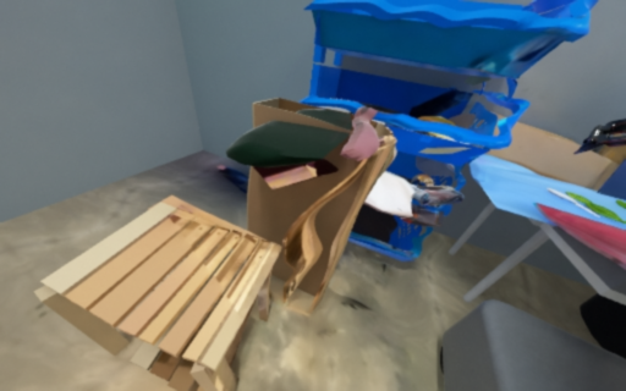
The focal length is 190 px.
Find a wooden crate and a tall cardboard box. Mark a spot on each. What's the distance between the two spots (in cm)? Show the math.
Wooden crate: pixel (173, 221), depth: about 48.0 cm
Tall cardboard box: pixel (336, 149), depth: about 39.3 cm
Offset across the image: about 43.0 cm
Depth offset = 48.0 - 39.3 = 8.7 cm
Distance = sqrt(offset across the image^2 + depth offset^2) = sqrt(43.0^2 + 8.7^2) = 43.9 cm
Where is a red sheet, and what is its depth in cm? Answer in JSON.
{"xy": [592, 235], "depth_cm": 41.2}
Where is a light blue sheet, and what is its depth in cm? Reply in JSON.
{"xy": [517, 197], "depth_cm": 53.0}
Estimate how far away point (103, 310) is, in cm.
31.0
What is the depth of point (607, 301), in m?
0.715
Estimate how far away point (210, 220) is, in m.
0.516
